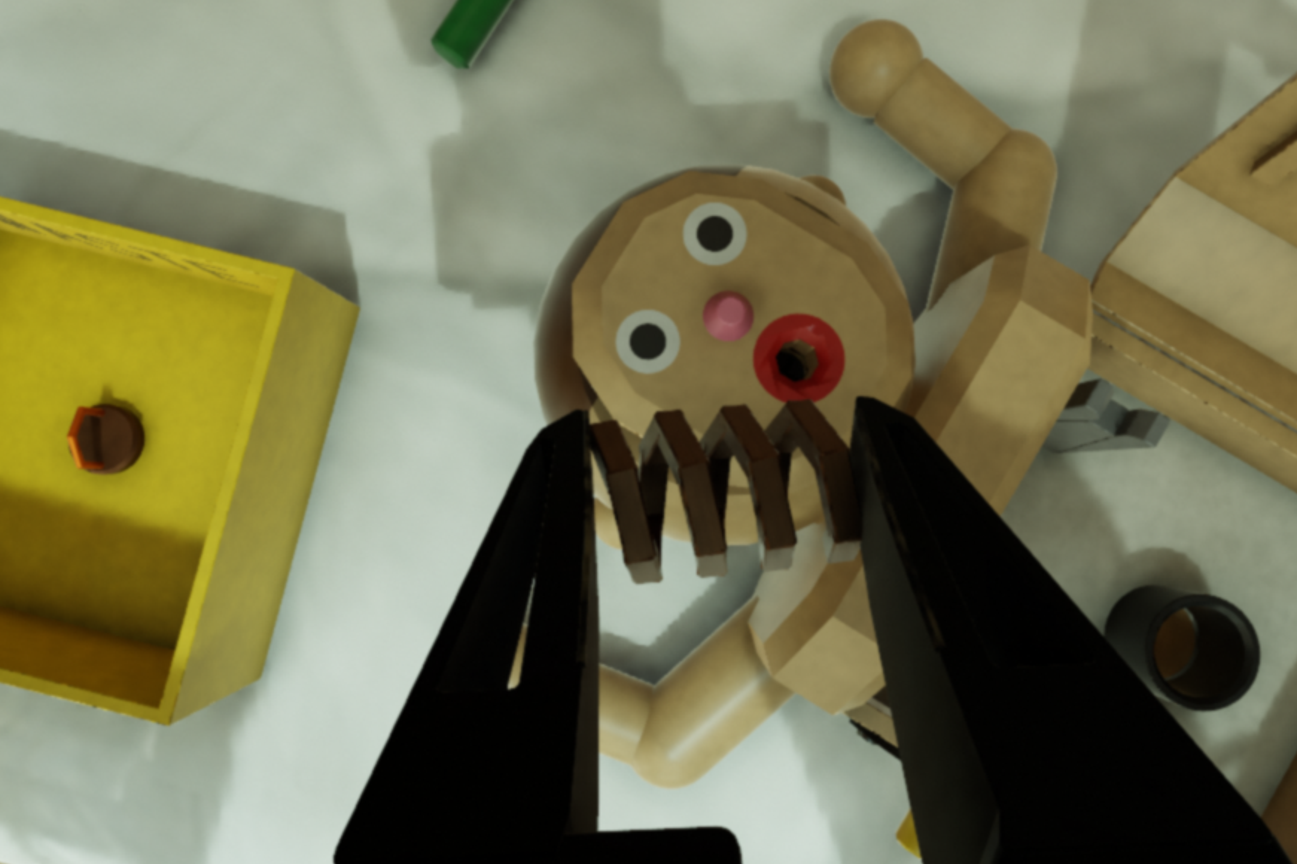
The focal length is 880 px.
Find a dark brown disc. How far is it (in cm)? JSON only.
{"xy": [115, 437], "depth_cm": 28.5}
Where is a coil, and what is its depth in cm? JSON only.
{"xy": [736, 423], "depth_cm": 11.7}
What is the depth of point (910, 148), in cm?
28.7
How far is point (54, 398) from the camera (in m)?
0.292
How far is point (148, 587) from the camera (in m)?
0.288
